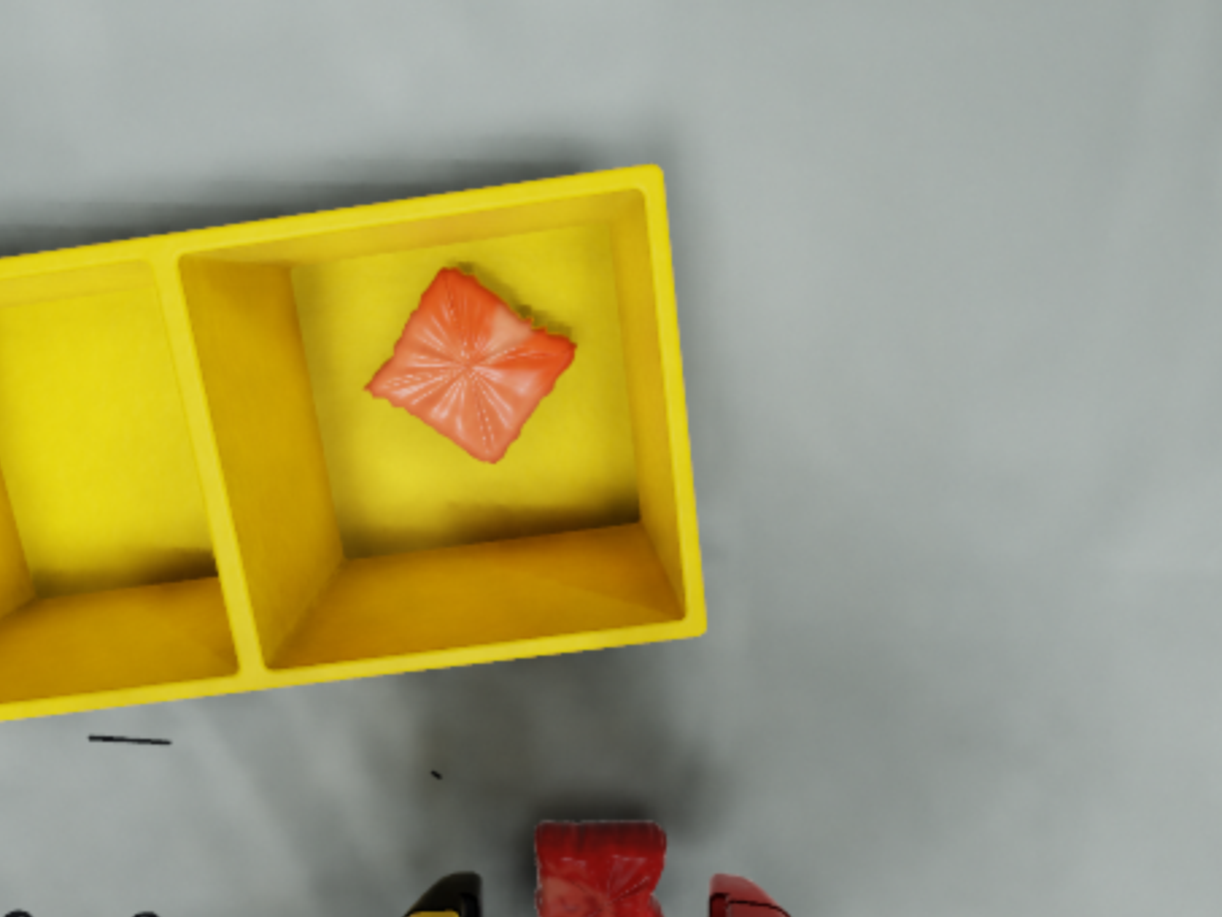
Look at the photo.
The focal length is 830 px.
* **object width the orange candy at (x=481, y=392):** 21 mm
